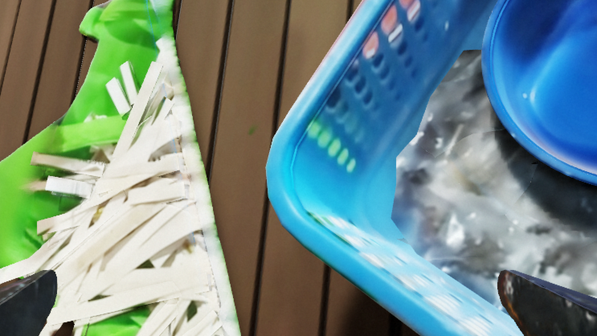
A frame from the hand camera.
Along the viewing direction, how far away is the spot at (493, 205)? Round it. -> 0.35 metres
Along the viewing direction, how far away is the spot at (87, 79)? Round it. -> 0.54 metres
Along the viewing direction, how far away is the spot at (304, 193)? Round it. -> 0.31 metres
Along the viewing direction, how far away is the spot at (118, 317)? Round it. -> 0.45 metres
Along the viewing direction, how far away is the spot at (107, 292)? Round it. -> 0.44 metres
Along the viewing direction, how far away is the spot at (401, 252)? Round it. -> 0.37 metres
